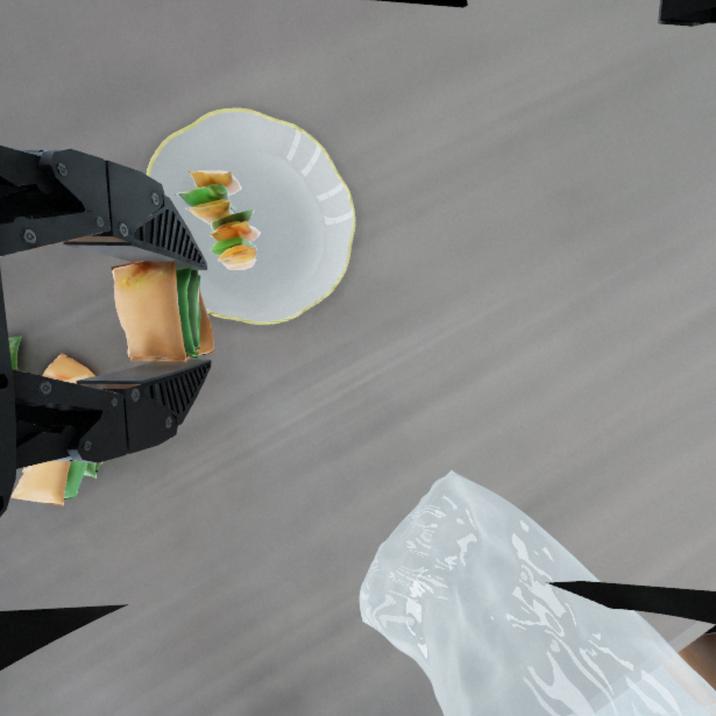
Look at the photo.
1. Which one is farther, camera-wise: pixel (686, 567) or pixel (399, 22)?
pixel (686, 567)
2. Find the depth of pixel (554, 212).
34.1 centimeters
3. How do pixel (342, 128) and pixel (363, 540) compare, which is closer to the camera?
pixel (342, 128)
4. please estimate depth for pixel (546, 348)
35.8 centimeters
5. Estimate the distance between the camera and pixel (465, 369).
34.1 centimeters
